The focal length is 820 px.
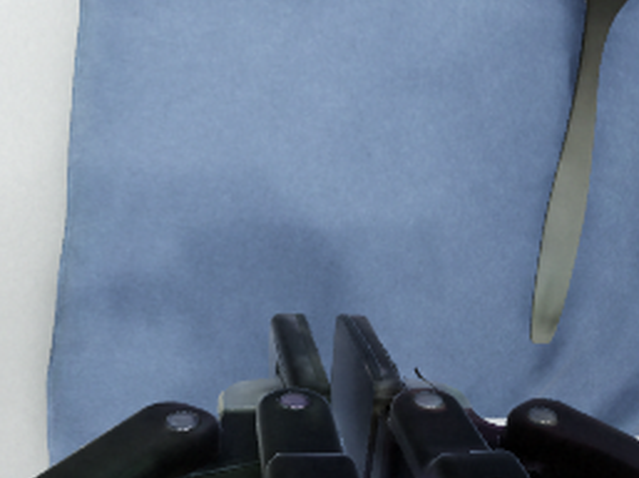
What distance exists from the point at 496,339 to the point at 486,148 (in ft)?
0.213

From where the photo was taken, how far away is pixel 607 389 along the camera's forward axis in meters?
0.278

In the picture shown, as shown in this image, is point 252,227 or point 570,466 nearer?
point 570,466

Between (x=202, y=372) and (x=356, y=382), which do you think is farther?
(x=202, y=372)

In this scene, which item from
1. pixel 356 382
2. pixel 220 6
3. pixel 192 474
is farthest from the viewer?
pixel 220 6

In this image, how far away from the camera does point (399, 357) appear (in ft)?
0.874

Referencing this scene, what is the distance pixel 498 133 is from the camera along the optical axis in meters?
0.244

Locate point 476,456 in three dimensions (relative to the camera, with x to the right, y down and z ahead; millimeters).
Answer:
(22, 29, 108)

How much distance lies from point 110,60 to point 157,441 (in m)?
0.144

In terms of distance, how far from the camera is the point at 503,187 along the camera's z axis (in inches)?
9.84

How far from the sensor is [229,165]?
0.788 ft

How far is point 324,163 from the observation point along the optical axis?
24.3 centimetres

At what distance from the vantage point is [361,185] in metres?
0.246

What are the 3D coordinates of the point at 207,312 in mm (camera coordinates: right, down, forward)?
(-35, 23, 254)

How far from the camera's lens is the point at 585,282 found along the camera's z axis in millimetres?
261

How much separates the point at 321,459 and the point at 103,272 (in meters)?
0.158

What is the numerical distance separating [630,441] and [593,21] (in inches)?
5.64

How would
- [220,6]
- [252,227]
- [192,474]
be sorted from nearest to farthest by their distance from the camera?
[192,474]
[220,6]
[252,227]

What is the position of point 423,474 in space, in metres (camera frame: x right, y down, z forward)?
(0.015, 0.033, 0.113)

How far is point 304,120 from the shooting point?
9.37 inches

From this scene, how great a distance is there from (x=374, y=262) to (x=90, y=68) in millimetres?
103

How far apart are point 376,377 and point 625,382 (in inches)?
6.69

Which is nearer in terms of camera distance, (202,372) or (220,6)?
(220,6)
